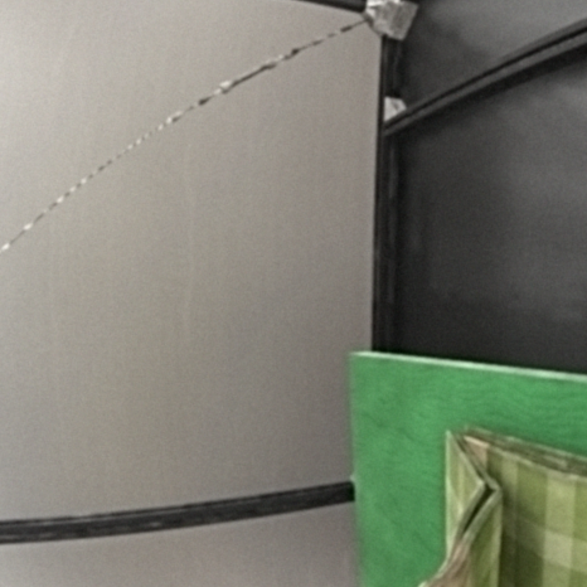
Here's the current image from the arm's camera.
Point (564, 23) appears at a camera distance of 29cm.
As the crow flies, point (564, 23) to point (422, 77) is 21cm.
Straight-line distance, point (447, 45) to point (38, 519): 63cm.
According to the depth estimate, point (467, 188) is 40cm from the camera.
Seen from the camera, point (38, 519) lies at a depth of 44cm.
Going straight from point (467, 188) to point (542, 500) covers 29cm.
